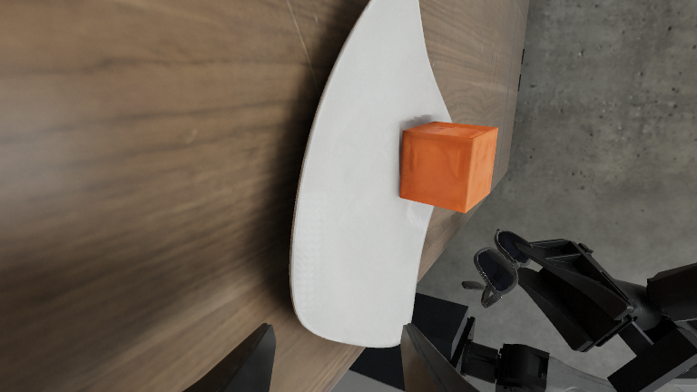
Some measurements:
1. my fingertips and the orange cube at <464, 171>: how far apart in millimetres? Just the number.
180
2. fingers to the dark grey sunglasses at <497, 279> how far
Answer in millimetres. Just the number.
284
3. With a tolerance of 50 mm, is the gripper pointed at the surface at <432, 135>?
No.
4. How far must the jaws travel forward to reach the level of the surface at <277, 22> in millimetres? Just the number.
107
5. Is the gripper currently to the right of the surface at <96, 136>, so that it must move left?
Yes.
